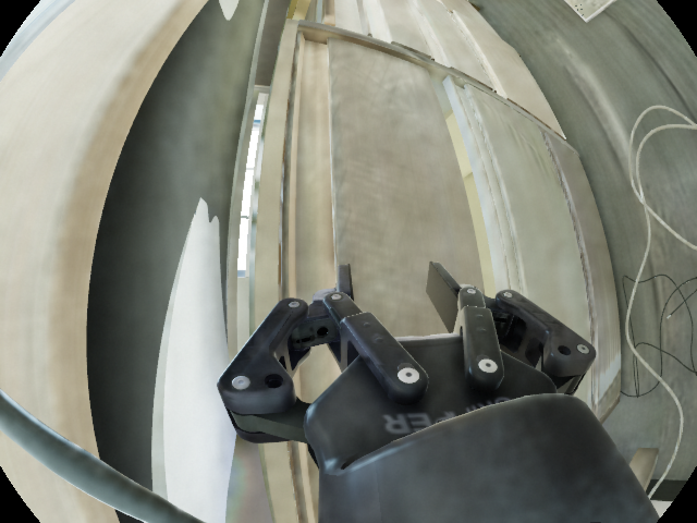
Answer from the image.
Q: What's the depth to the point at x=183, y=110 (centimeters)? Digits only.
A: 28.2
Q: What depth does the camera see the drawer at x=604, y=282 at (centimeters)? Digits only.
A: 40.5
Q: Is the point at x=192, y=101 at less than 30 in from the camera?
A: yep
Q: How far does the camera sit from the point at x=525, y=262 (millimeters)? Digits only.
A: 292
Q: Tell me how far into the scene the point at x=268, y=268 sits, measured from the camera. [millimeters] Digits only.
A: 186
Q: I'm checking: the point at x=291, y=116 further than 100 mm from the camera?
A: yep
